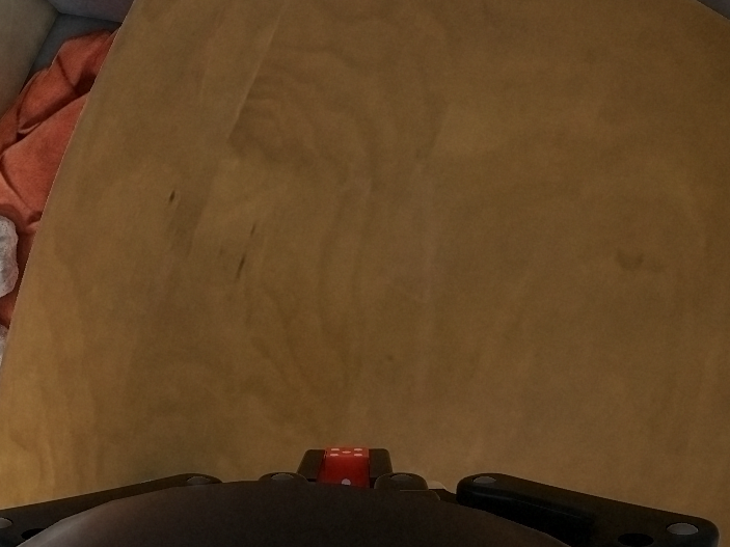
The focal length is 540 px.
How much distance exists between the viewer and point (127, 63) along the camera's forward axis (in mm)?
263

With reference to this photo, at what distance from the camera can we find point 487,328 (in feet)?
0.841

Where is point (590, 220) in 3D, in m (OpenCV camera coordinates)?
(0.116, -0.028, 0.262)

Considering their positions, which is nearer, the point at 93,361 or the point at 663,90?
the point at 93,361

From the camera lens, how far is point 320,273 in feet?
0.841

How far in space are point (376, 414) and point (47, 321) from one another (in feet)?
0.587

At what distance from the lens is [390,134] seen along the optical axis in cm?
26.3

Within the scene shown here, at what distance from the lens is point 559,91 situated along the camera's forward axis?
26.8 centimetres

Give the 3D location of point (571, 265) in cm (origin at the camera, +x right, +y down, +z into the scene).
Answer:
(10.5, -0.5, 26.0)

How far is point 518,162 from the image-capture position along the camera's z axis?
0.264m

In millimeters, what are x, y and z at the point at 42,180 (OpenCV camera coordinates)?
(-290, -88, 422)

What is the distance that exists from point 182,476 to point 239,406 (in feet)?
0.465

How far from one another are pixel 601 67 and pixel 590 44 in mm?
16

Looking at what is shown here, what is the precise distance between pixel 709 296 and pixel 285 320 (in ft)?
0.763

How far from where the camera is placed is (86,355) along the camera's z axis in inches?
9.83

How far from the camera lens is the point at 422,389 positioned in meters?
0.253

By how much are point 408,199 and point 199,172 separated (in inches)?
4.12

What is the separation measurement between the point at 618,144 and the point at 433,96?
0.104 metres

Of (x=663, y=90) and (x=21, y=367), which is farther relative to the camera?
(x=663, y=90)

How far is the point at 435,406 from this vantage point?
0.253 m
